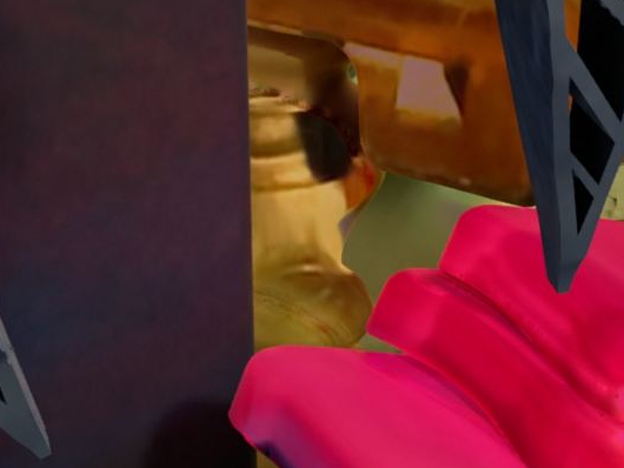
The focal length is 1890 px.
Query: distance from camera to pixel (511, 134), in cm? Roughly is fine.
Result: Around 67 cm.
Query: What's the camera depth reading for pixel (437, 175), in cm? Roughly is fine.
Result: Roughly 70 cm.
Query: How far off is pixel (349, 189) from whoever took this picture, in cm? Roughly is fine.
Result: It's 77 cm away.
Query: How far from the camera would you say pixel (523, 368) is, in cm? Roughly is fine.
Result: About 38 cm.
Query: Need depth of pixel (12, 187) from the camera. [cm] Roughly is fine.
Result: I'd say 38 cm.
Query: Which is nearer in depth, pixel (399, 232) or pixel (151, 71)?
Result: Looks like pixel (151, 71).
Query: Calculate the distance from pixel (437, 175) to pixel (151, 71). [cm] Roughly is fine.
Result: It comes to 30 cm.
